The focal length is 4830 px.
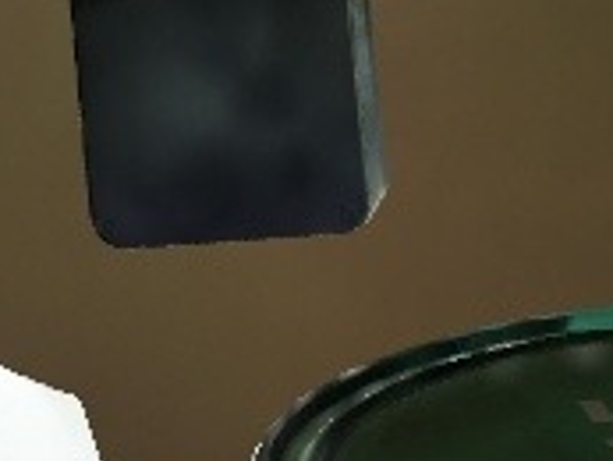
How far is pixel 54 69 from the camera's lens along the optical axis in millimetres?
2374

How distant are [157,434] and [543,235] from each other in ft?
0.813

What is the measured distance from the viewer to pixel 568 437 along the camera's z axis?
1.392ft

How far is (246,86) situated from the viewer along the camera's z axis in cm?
36.3

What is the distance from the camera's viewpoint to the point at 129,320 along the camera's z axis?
238.8 centimetres

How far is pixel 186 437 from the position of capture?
238.8 cm

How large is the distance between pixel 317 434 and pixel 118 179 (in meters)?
0.067

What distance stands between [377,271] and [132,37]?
1.949m

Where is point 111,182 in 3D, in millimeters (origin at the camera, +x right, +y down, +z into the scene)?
(-15, -4, 367)

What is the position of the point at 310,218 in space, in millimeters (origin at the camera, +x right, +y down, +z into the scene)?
(0, -1, 365)

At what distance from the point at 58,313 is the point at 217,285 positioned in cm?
9.5

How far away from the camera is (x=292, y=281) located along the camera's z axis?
2336 millimetres

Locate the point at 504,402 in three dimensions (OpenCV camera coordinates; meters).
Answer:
(0.018, 0.015, 0.434)

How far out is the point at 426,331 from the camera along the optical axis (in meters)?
2.306

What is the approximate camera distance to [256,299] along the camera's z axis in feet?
7.706

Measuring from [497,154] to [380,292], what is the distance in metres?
0.098

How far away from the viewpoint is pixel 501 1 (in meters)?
2.245
